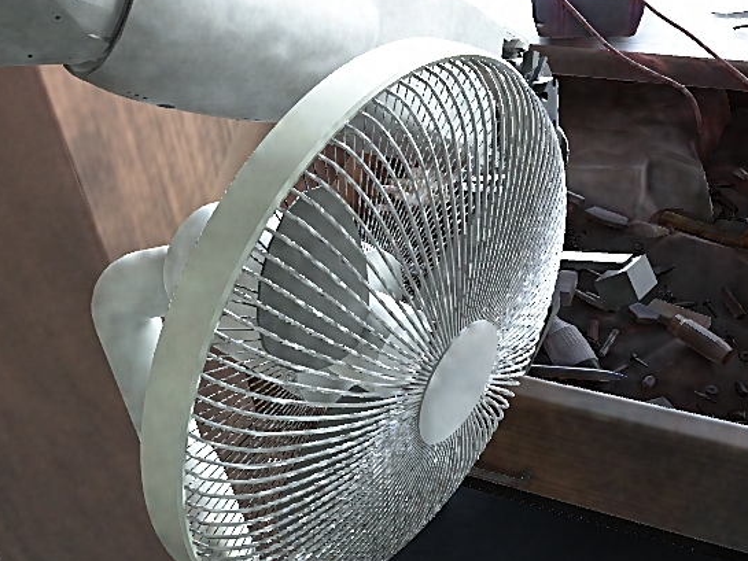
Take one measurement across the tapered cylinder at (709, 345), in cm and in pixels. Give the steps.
Real size ≈ 4.4 cm
Opposite edges: (679, 325), (730, 359)
Apparent size = √((730 - 679)² + (359 - 325)²) = 61 px
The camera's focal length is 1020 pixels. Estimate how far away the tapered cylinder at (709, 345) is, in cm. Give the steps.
Depth = focal length × real size / apparent size = 1020 × 4.4 / 61 = 73.6 cm
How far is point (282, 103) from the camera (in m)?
0.568
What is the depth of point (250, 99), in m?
0.555
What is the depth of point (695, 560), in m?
1.333
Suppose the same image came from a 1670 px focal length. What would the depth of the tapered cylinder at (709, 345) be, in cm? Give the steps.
Depth = focal length × real size / apparent size = 1670 × 4.4 / 61 = 120.5 cm
